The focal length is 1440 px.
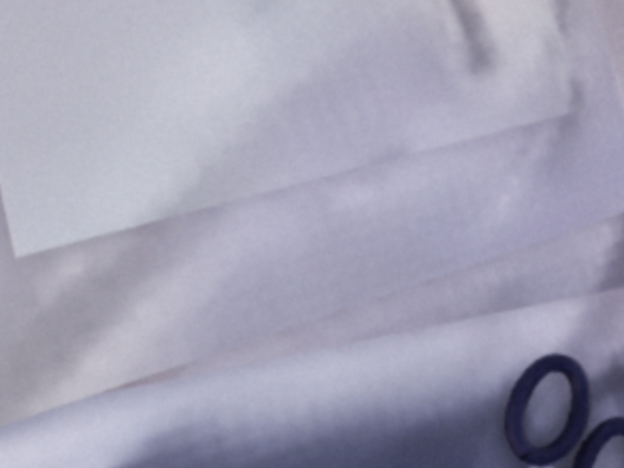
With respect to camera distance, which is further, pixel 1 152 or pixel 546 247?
pixel 546 247

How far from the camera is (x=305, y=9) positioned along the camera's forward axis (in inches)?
17.21

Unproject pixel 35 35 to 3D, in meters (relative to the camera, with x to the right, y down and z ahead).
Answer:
(-0.075, -0.054, 0.389)

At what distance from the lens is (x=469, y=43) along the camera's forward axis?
46.7 centimetres

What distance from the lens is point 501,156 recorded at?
467 mm

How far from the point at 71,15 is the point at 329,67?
3.28 inches

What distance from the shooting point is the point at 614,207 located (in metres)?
0.487

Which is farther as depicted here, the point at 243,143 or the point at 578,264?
the point at 578,264

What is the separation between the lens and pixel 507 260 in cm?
46.1

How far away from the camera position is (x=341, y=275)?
425mm

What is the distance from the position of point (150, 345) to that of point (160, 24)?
3.65 inches

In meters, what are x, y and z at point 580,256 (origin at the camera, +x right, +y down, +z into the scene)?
(0.087, 0.007, 0.477)

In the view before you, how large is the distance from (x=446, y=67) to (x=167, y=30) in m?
0.098

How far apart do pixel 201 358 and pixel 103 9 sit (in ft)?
0.333

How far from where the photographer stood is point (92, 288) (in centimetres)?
38.3

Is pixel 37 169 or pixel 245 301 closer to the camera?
pixel 37 169

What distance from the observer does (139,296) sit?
390mm
